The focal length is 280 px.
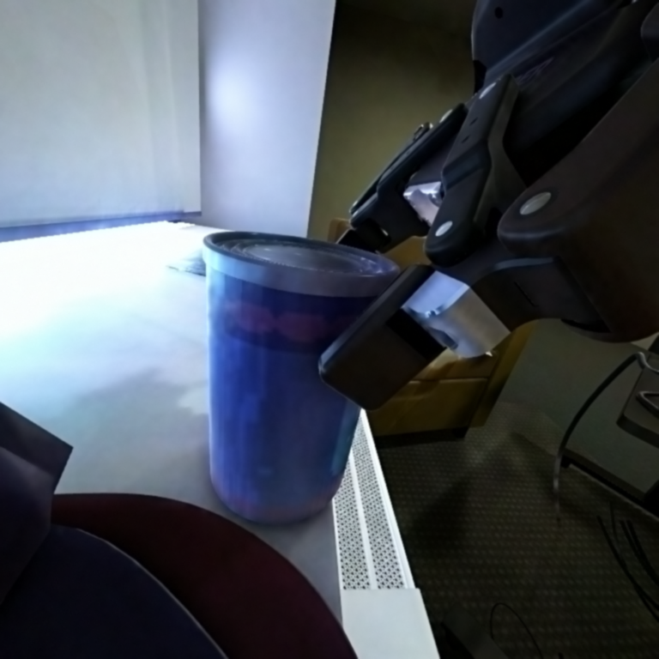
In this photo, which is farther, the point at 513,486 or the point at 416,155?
the point at 513,486

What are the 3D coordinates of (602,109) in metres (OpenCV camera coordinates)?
(0.062, -0.050, 0.063)

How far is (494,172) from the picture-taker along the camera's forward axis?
0.060 metres

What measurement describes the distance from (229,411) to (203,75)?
1.062 meters

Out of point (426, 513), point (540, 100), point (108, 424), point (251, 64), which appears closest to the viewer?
point (540, 100)

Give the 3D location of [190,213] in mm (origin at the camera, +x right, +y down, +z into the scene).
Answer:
(-409, -341, 810)

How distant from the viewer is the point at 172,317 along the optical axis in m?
0.289

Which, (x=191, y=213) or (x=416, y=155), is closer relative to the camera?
(x=416, y=155)

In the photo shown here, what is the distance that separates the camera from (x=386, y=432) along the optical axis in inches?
43.78

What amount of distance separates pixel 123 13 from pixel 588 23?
2.366ft

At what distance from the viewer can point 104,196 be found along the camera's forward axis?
1.526 feet

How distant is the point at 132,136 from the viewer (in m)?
0.519

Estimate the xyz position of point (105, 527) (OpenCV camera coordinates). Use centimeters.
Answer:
(-6.3, 5.5, 7.7)

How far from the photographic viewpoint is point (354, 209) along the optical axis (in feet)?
0.523

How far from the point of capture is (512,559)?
87.4 centimetres

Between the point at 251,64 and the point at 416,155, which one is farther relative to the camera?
the point at 251,64

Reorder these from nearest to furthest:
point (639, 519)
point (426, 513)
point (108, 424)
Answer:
point (108, 424), point (426, 513), point (639, 519)

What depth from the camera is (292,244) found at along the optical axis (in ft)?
0.432

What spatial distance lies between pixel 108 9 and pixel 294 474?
71.8cm

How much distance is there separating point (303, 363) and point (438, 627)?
999mm

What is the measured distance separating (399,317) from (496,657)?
38.17 inches

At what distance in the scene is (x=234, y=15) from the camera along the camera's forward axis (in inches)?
29.01

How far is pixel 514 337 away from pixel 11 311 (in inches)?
50.99
